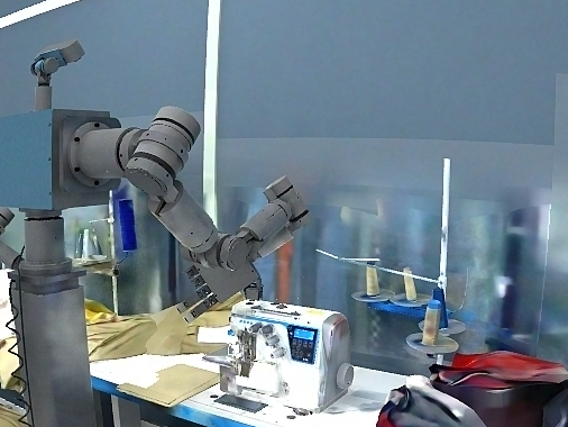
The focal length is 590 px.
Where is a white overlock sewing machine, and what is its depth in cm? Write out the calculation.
Position in the image: (317, 330)
Edges: (279, 404), (294, 305)
Span in the image = √((294 − 279)² + (404 − 305)²) = 100 px
Actual span ≈ 26.1 cm
Depth = focal length × actual span ÷ span in the image = 590 × 26.1 ÷ 100 = 154.0 cm
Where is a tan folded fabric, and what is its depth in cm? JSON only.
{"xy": [162, 383], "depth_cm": 158.4}
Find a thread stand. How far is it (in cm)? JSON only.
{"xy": [362, 294], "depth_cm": 173.6}
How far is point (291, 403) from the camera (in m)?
1.495
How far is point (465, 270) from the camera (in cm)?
166.3
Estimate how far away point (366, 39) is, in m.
1.676
